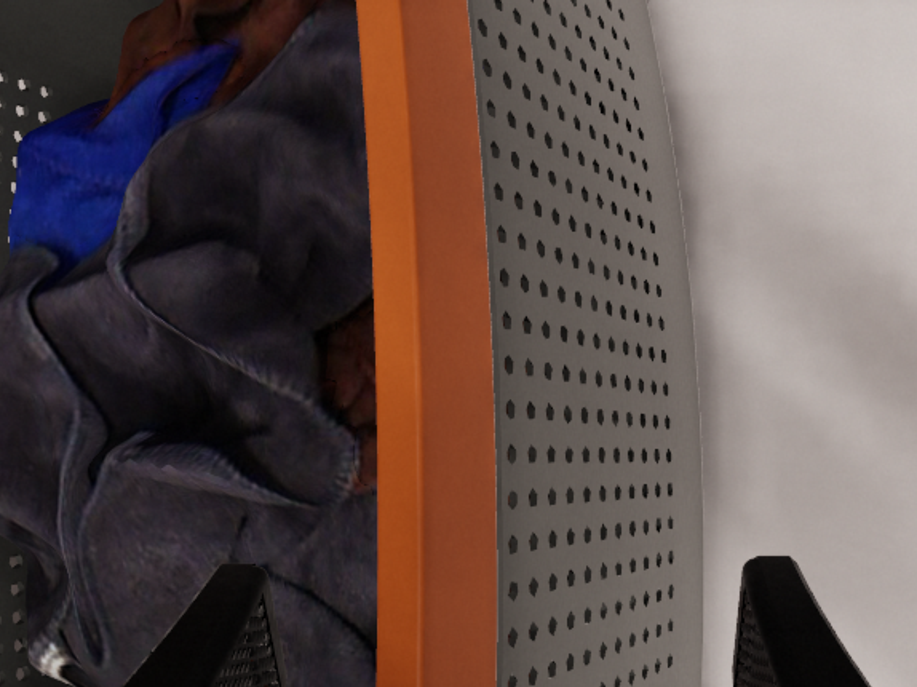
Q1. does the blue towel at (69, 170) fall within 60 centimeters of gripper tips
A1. Yes

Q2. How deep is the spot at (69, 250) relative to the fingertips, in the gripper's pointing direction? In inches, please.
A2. 9.7 inches

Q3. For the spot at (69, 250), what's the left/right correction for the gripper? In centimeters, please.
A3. Left 16.4 centimeters

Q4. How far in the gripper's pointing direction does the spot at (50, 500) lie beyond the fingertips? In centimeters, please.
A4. 18.3 centimeters

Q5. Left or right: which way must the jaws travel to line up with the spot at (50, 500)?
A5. Left

